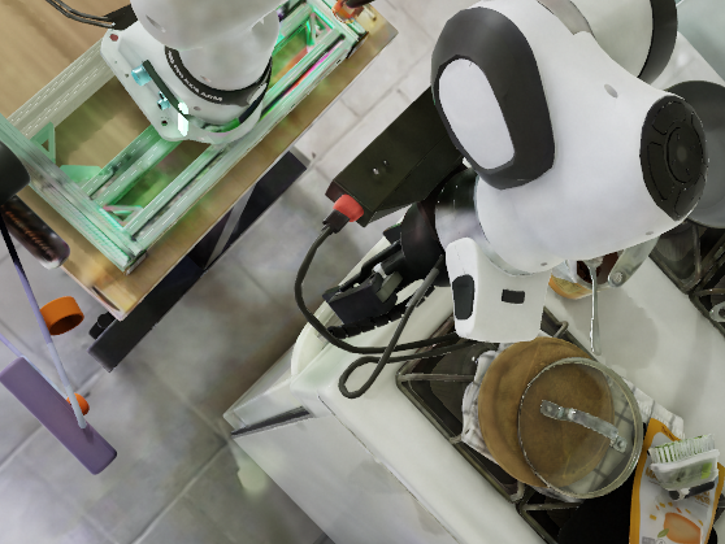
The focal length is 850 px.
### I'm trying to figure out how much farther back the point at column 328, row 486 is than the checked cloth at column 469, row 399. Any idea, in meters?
0.39 m.

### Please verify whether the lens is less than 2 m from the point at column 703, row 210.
Yes.

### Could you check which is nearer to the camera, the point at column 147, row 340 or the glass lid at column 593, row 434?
The glass lid at column 593, row 434.

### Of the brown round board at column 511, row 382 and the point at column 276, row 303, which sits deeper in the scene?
The point at column 276, row 303.

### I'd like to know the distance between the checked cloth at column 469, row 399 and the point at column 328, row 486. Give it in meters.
0.47 m.

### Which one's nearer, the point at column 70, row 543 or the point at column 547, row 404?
The point at column 547, row 404.

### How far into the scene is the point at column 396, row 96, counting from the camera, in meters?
2.15 m.

